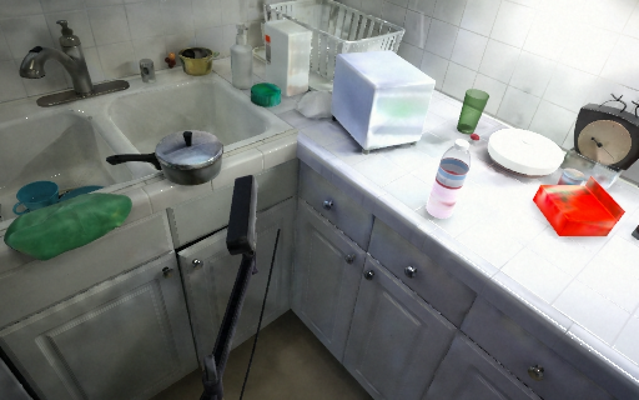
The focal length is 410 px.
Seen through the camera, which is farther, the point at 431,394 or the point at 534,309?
the point at 431,394

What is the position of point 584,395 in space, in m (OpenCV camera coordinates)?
(0.502, 0.370, 0.786)

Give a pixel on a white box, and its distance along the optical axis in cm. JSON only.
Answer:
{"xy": [285, 73], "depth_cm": 133.4}

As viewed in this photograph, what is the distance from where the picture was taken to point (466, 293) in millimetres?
921

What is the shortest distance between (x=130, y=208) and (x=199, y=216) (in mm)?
204

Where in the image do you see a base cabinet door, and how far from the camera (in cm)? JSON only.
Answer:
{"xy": [381, 351], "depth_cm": 129.2}

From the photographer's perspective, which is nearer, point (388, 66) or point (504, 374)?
point (504, 374)

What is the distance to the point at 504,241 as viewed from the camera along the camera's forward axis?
926mm

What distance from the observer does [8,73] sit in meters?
1.178

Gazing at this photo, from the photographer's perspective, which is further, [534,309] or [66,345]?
[66,345]

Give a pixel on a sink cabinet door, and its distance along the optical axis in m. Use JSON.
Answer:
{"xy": [100, 340], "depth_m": 1.102}

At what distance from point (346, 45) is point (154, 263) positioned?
2.901 feet

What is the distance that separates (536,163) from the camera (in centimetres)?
109.3

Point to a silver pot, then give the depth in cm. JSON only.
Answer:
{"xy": [185, 178], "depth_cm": 96.6}

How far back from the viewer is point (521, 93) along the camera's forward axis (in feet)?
4.209

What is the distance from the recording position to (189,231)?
1.106 m

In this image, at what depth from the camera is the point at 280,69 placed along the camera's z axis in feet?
4.419

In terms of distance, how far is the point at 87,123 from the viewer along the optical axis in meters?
1.241

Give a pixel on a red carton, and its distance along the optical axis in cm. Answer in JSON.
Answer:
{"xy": [569, 201], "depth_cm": 97.8}

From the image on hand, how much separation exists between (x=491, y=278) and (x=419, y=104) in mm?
502

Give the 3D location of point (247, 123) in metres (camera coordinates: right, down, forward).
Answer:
(-0.232, -0.249, 1.344)

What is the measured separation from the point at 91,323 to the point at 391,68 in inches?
40.22
